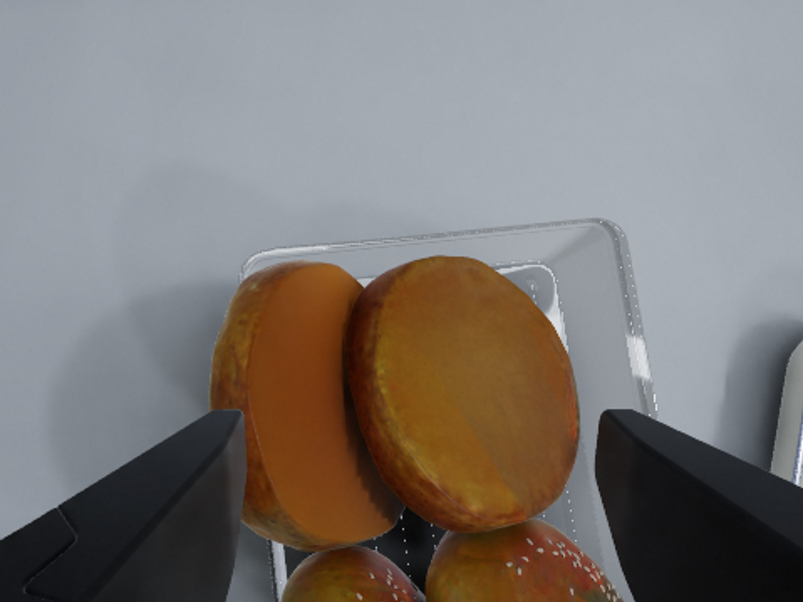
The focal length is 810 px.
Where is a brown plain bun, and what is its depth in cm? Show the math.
Pixel: (466, 408)
Edges: (431, 256), (498, 527)
Apparent size = sqrt((498 - 431)**2 + (527 - 256)**2) = 279 px
Actual size ~ 9.6 cm
Distance = focal length * actual size / apparent size = 810 * 9.6 / 279 = 27.9 cm
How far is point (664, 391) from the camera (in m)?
0.332
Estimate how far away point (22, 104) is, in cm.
31.1
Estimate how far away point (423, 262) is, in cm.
28.6
